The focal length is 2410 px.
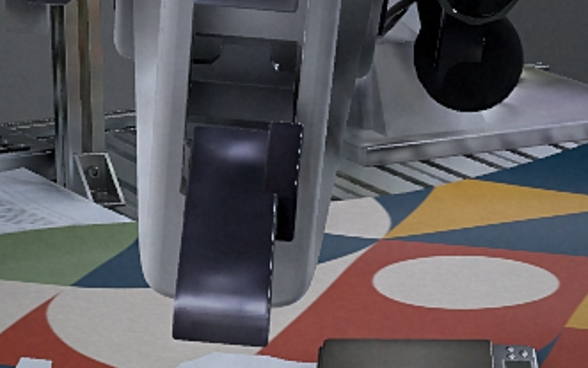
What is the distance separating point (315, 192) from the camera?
20.06 inches

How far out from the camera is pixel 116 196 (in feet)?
5.927

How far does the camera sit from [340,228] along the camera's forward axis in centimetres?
172.1

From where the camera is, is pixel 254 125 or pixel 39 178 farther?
pixel 39 178

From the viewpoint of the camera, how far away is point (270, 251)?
43.1cm

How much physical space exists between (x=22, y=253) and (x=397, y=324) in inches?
11.73

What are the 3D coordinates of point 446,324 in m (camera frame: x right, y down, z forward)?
(0.095, 0.087, 1.499)

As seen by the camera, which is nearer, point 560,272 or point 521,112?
point 560,272

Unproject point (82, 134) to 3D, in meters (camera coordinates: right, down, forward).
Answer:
(-0.159, -0.038, 1.820)

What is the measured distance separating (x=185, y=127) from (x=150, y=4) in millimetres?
55

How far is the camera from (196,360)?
4.684ft

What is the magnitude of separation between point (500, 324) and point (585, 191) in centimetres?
34.2

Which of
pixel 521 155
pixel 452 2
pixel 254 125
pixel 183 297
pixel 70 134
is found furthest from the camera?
pixel 521 155

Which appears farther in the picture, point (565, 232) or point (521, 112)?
point (521, 112)

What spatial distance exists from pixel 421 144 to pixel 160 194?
142.2cm

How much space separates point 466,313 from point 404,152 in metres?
0.414

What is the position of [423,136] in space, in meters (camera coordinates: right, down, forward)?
(0.104, -0.039, 1.942)

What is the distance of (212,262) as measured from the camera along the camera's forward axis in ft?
1.399

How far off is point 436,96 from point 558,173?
50.81 inches

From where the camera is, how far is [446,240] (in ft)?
5.527

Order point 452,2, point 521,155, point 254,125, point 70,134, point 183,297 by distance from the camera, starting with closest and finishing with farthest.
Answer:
point 183,297 → point 254,125 → point 452,2 → point 70,134 → point 521,155

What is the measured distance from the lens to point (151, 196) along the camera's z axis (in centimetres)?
51.2

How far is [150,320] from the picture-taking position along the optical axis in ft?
4.952
